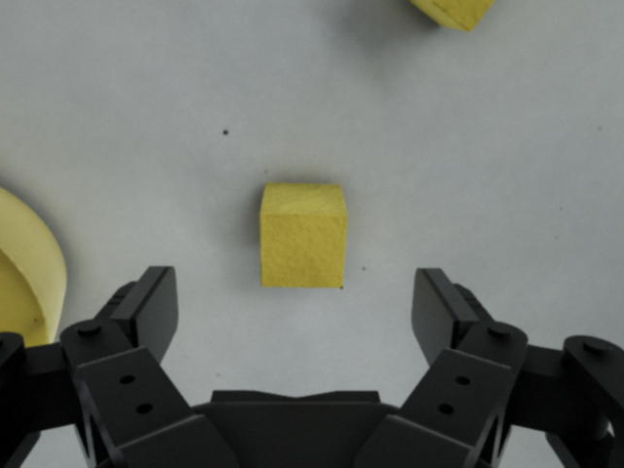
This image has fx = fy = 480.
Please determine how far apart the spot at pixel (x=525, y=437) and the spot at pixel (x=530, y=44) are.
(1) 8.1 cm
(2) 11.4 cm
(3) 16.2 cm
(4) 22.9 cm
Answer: (4)
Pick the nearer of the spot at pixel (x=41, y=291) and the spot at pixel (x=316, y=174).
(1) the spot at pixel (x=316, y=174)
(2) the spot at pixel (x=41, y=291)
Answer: (2)
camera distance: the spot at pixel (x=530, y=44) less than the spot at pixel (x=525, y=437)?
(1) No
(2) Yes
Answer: (2)
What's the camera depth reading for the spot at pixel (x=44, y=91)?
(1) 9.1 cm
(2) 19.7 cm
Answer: (2)
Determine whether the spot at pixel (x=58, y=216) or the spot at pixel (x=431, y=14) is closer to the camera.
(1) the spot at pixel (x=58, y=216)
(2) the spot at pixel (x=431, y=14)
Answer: (2)
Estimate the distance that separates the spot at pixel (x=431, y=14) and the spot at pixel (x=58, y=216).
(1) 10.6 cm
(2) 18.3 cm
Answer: (2)
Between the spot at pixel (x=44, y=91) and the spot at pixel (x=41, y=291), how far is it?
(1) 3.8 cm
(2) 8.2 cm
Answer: (2)
